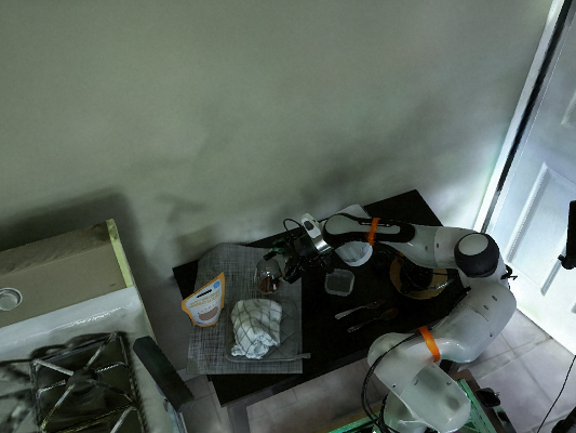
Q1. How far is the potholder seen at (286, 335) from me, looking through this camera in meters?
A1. 1.81 metres

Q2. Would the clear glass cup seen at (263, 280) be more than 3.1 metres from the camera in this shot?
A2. No

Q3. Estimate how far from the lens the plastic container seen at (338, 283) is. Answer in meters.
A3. 1.94 metres

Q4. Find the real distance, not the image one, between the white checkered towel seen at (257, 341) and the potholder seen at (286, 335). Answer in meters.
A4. 0.13 metres

